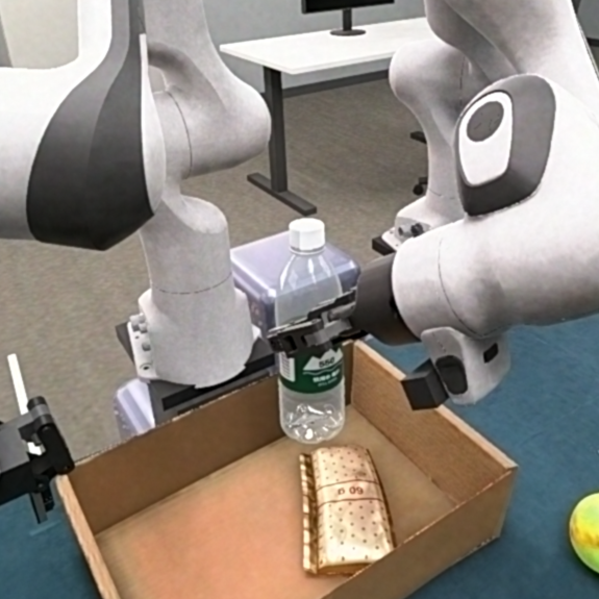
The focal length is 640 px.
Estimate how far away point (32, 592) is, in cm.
62.4
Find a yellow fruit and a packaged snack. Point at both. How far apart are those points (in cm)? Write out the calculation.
Yellow fruit: at (595, 524), depth ≈ 60.3 cm
Packaged snack: at (331, 547), depth ≈ 62.7 cm
Difference in the image plane ≈ 25.1 cm
Depth difference = 62.7 - 60.3 = 2.4 cm
Total distance = √(difference in the image plane² + depth difference²) = √(25.1² + 2.4²) = 25.2 cm
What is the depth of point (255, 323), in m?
1.104
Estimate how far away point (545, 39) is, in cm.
56.9
